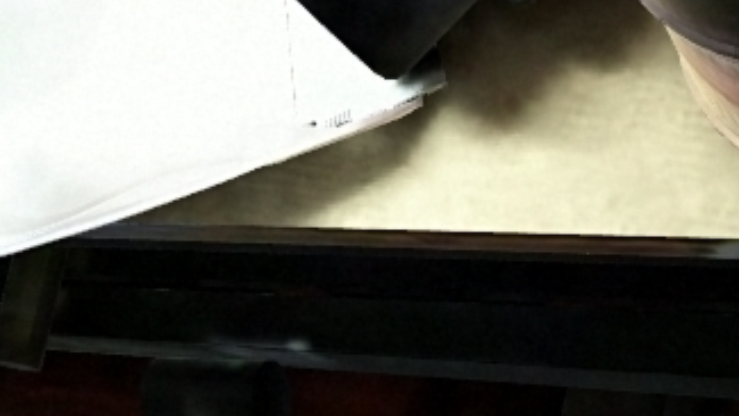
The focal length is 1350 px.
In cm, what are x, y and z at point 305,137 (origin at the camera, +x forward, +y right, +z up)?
(35.6, -1.7, 1.9)

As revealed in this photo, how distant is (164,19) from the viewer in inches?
15.88

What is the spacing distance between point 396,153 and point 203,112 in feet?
0.20

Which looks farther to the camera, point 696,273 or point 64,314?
point 64,314

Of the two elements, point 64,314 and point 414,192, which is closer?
point 414,192

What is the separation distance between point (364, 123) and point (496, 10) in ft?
0.16

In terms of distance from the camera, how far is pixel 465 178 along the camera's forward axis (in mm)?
347

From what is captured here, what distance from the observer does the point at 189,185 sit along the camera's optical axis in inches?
13.60

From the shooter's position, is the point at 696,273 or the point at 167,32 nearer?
the point at 167,32

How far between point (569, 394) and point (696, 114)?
0.50 meters

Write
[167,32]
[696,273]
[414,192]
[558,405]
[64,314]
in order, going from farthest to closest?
[558,405] → [64,314] → [696,273] → [167,32] → [414,192]

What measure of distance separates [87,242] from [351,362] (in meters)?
0.14

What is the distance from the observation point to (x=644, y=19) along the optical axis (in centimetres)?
33.9

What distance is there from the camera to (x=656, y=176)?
325 millimetres

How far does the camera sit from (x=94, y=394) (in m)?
0.95

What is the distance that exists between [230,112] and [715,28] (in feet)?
0.55

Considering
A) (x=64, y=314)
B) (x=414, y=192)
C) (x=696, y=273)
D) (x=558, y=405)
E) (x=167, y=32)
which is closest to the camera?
(x=414, y=192)

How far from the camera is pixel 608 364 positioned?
483 millimetres

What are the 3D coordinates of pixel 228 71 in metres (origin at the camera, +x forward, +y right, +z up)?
(0.386, -0.040, 0.039)

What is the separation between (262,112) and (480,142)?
0.202ft

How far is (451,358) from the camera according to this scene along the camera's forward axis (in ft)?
1.67

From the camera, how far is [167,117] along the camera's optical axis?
1.282ft

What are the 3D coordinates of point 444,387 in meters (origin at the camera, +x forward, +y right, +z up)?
(0.866, 0.048, -0.116)
